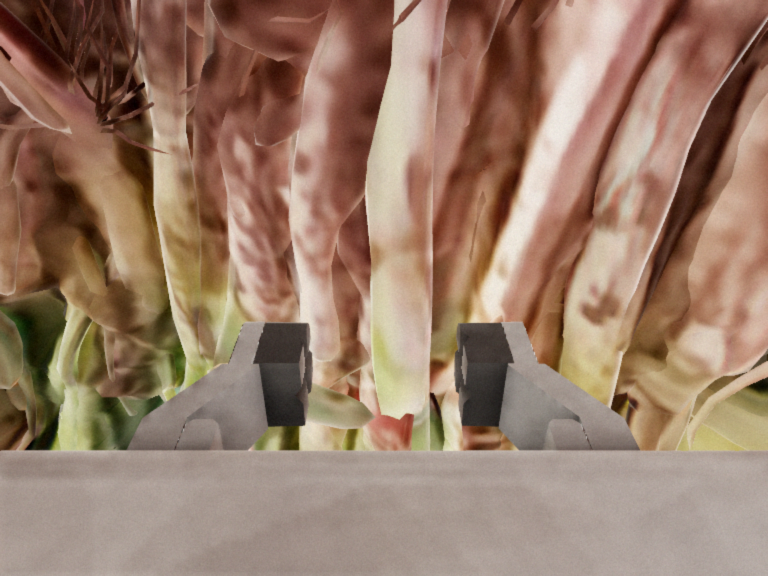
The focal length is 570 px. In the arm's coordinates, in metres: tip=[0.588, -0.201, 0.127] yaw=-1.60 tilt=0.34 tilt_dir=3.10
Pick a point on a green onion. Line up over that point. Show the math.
Green onion: pixel (397, 313)
Going straight down, the gripper lands at: (384, 217)
Error right in the image ≈ 0.005 m
Error up in the image ≈ -0.037 m
Image right, in the arm's axes = (cos(yaw), sin(yaw)) = (cos(-1.60), sin(-1.60)) = (-0.029, -1.000)
Image up, in the arm's axes = (-sin(yaw), cos(yaw)) = (1.000, -0.029)
Move = error right * image right + error up * image up = 0.005 * (-0.029, -1.000) + (-0.037) * (1.000, -0.029) = (-0.037, -0.004) m
New position = tip + move = (0.588, -0.201) + (-0.037, -0.004) = (0.551, -0.205) m
Distance to move = sqrt((-0.037)^2 + (-0.004)^2) = 0.037 m
Lined up before the move (within 0.02 m)? 0.037 >= 0.02, so no
